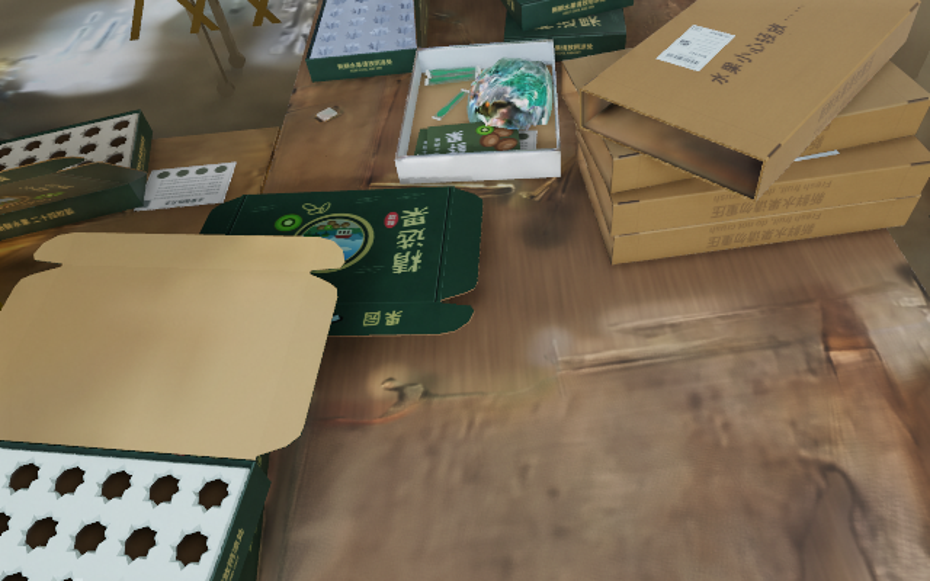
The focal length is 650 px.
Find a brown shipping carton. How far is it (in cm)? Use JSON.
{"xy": [788, 74], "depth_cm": 100.9}
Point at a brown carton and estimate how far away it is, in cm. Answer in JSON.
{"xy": [897, 95], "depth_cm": 107.1}
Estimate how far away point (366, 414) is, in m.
1.044
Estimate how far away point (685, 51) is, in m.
1.082
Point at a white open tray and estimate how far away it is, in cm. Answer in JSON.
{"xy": [515, 164], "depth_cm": 135.8}
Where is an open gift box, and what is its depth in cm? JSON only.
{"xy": [93, 186], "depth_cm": 133.2}
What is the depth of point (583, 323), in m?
1.118
